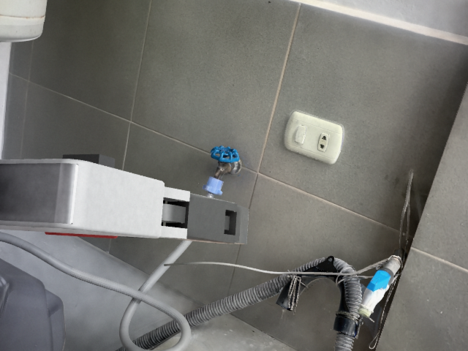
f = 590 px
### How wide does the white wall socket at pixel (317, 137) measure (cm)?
7.8

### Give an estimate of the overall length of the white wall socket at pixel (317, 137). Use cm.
11.9

